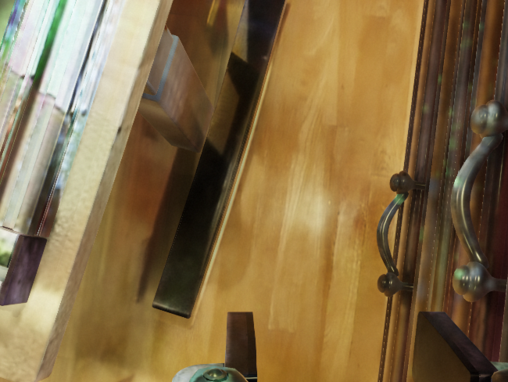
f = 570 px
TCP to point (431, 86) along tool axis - 31.5 centimeters.
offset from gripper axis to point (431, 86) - Right 13.2 centimeters, up 6.8 centimeters.
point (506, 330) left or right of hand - Right.
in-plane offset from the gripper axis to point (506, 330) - Right 8.6 centimeters, down 2.8 centimeters.
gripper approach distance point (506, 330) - 6.6 centimeters.
